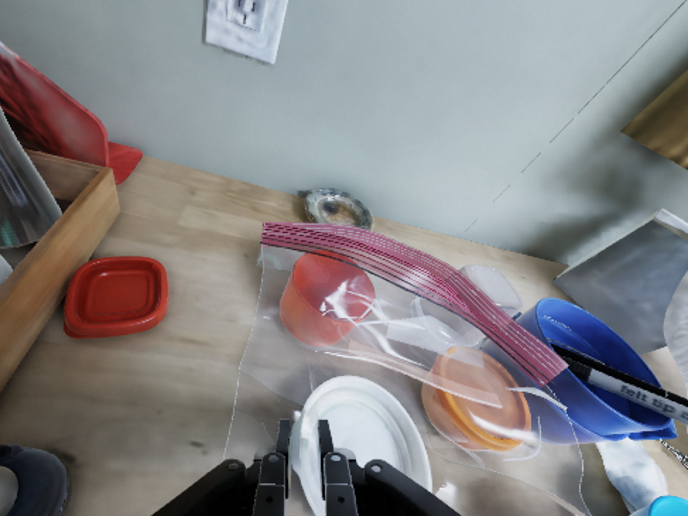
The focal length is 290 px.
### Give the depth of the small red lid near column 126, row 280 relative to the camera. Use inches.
Around 8.2 inches.

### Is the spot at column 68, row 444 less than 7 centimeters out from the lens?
No

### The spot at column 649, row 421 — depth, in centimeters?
26.5 centimeters from the camera.

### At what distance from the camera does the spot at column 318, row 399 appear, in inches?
That's 8.6 inches.

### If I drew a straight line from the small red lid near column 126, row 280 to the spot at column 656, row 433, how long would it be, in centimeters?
I get 44.4 centimeters.

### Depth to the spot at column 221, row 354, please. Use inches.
Depth: 8.4 inches.

